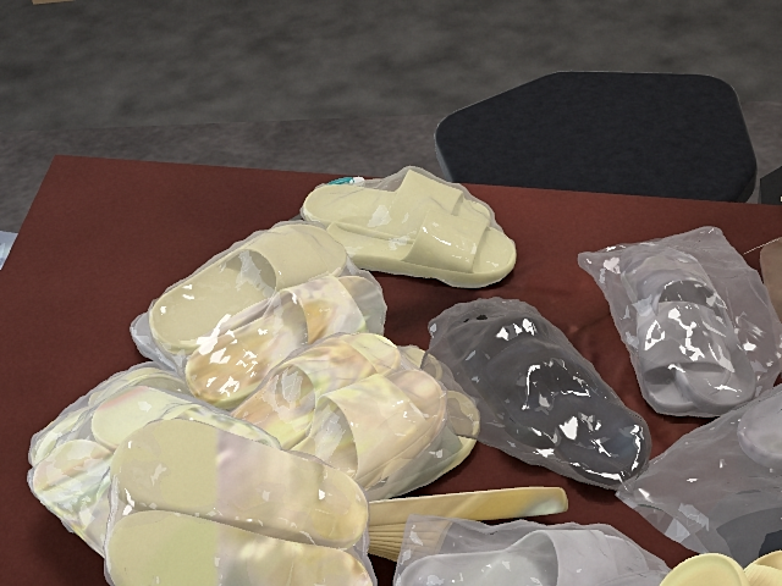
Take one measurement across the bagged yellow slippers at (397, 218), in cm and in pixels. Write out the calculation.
Actual size: about 30.0 cm
Edges: (304, 201), (514, 241)
Size in pixels = sqrt((514 - 304)^2 + (241 - 201)^2) = 214 px
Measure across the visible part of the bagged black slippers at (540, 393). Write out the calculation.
Actual size: about 15.1 cm
Edges: (486, 444), (581, 355)
Size in pixels = sqrt((581 - 486)^2 + (444 - 355)^2) = 130 px
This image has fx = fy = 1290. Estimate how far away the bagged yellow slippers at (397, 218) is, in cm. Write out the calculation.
Distance = focal length * actual size / size in pixels = 1290 * 30.0 / 214 = 180.8 cm
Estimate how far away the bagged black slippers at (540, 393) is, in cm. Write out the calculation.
Distance = focal length * actual size / size in pixels = 1290 * 15.1 / 130 = 149.8 cm
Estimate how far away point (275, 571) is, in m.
1.184
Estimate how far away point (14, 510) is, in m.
1.464
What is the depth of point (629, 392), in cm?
149.6
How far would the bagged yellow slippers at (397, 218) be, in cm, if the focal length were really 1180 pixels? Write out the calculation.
Distance = focal length * actual size / size in pixels = 1180 * 30.0 / 214 = 165.4 cm
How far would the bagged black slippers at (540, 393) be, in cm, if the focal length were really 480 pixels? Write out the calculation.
Distance = focal length * actual size / size in pixels = 480 * 15.1 / 130 = 55.8 cm
